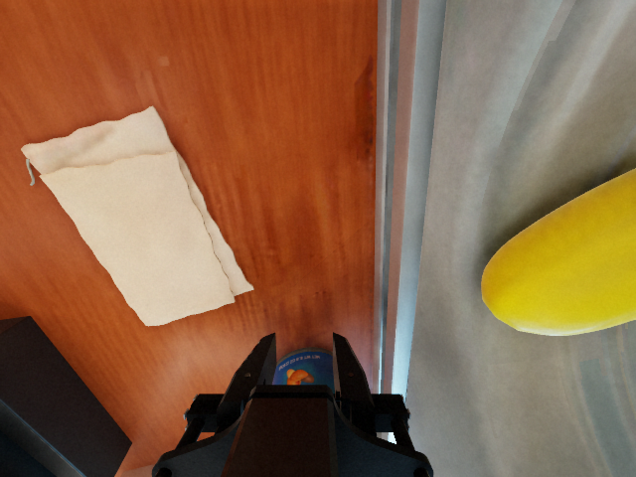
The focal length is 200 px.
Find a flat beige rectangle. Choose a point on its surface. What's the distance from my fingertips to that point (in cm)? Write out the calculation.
Where the fingertips would meet: at (304, 348), depth ≈ 14.1 cm
Flat beige rectangle: at (152, 255), depth ≈ 12.6 cm
Forward = object depth − fingertip depth = 12.6 − 14.1 = -1.5 cm
Right of the fingertips ≈ -9.3 cm
Down from the fingertips ≈ -6.5 cm
Straight-line distance = √(forward² + right² + down²) = √((-1.5)² + (-9.3)² + (-6.5)²) = 11.4 cm
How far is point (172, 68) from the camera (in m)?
0.098
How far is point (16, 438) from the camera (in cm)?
12.9
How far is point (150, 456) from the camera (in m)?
0.208
